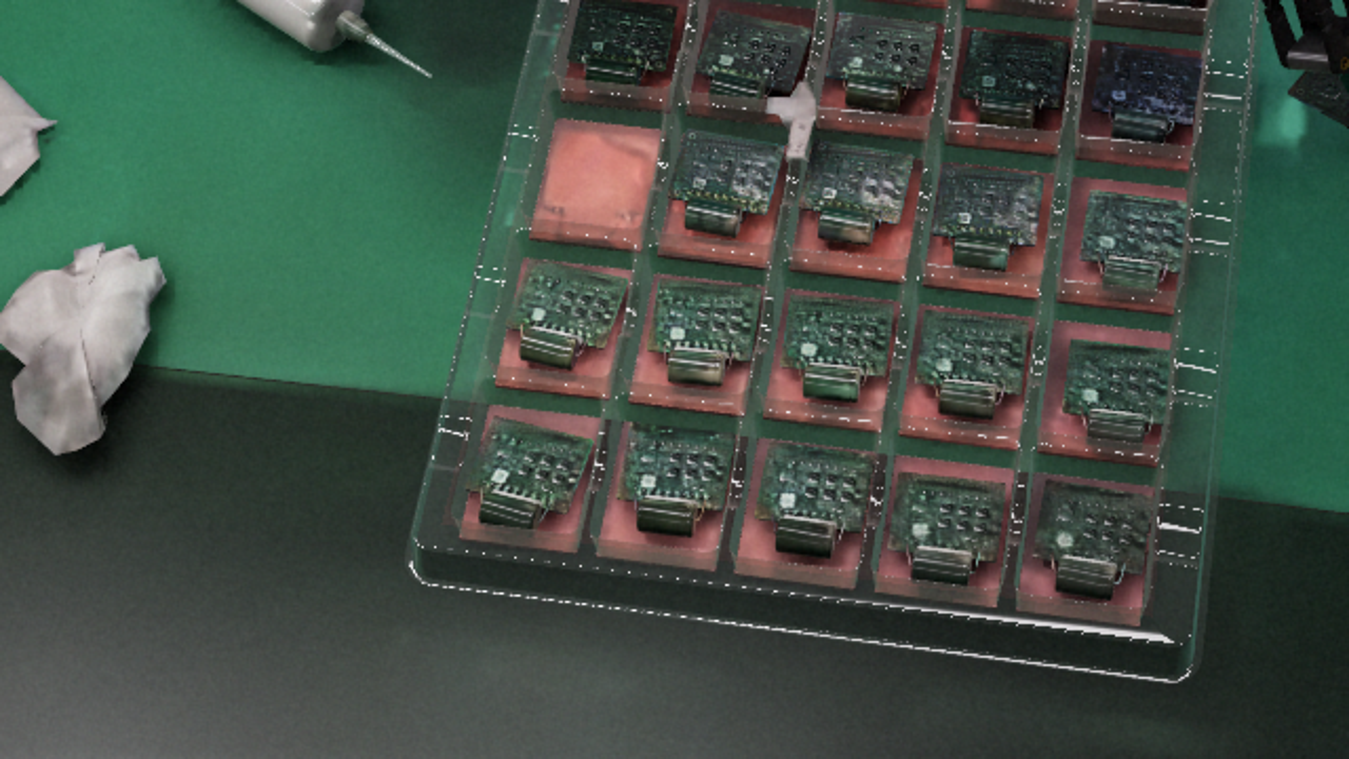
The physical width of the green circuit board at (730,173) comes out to 5 centimetres.
